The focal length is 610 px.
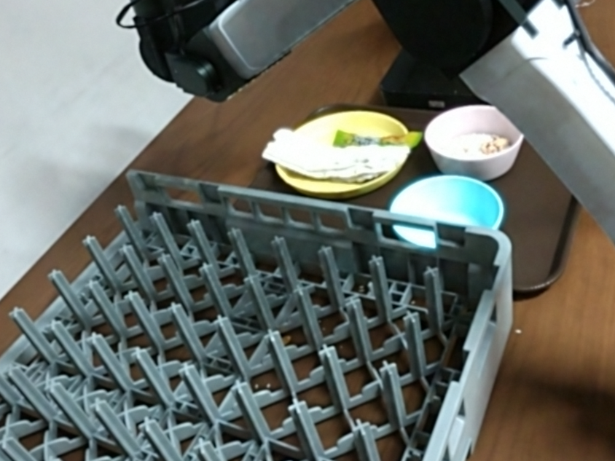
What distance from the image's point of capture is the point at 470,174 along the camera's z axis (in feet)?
2.409

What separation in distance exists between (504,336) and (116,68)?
2.211ft

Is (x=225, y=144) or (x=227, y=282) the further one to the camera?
(x=225, y=144)

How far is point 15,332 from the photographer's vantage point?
73.1 centimetres

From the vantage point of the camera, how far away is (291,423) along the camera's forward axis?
540mm

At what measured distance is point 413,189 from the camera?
0.699 meters

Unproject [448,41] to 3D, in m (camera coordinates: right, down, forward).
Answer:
(0.082, -0.109, 0.349)

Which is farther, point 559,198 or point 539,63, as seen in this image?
point 559,198

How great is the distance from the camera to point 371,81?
1.006 metres

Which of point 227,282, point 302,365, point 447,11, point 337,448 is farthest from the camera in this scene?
point 227,282

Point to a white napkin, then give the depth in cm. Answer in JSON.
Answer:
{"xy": [356, 168], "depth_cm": 77.9}

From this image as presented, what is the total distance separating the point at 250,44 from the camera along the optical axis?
488 mm

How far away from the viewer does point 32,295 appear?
77.5 cm

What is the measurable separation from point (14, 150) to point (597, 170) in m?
0.680

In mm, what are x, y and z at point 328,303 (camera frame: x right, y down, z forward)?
(24, 78, 663)

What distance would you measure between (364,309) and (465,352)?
191 mm

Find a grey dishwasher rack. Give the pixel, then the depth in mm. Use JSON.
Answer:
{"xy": [478, 285], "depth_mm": 588}

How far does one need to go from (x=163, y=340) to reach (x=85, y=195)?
34.2cm

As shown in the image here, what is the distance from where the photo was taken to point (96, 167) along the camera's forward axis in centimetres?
90.3
